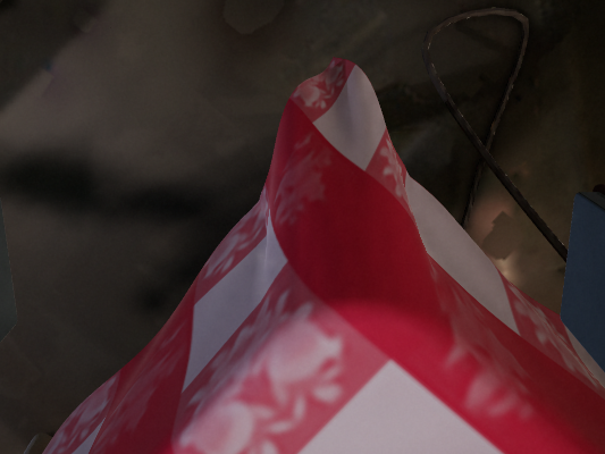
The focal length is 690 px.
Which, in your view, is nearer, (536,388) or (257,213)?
(536,388)

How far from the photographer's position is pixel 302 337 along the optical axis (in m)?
0.291

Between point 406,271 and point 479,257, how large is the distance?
0.150 m

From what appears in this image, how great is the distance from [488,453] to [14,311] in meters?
0.258

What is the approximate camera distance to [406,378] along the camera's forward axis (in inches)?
11.64

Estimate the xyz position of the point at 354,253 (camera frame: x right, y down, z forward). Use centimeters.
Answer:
(2.4, 1.2, 32.3)

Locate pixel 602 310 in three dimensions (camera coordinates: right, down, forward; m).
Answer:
(0.038, 0.010, 0.087)

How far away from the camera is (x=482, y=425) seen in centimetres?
30.3

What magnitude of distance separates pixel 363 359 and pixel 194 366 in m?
0.109

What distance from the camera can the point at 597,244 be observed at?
0.290 ft

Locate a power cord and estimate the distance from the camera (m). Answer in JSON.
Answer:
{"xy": [513, 75], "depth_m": 0.986}

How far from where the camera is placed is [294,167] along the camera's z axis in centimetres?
40.1

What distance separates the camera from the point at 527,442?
30.6 cm

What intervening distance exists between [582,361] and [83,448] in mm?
338

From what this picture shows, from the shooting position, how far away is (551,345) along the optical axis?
16.22 inches

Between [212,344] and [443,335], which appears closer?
[443,335]

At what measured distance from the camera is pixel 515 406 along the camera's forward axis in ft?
0.991

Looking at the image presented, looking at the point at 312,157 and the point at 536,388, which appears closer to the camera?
the point at 536,388
